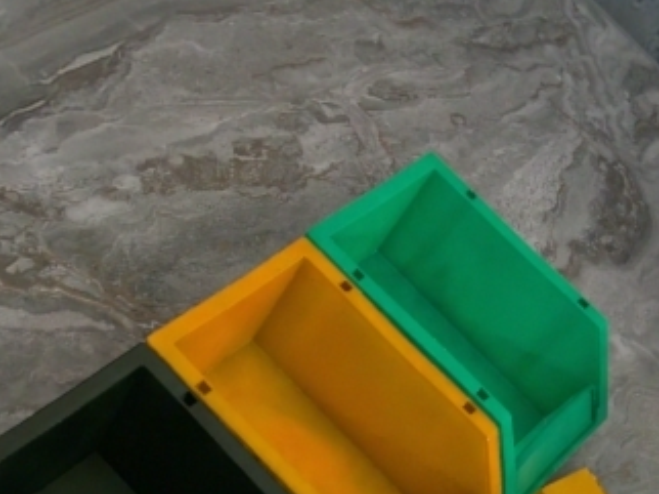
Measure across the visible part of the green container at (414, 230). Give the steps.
Real span ≈ 18.5 cm
Edges: (387, 180), (574, 450)
Span in pixels = √((574 − 387)² + (450 − 180)²) = 328 px
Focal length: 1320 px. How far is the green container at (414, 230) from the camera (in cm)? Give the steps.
Distance from the camera = focal length × real span / span in pixels = 1320 × 18.5 / 328 = 74.5 cm
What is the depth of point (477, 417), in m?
0.662
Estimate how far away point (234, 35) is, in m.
0.859
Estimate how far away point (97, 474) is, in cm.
64.1
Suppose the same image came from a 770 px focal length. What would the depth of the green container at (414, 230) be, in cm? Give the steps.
Distance from the camera = focal length × real span / span in pixels = 770 × 18.5 / 328 = 43.4 cm
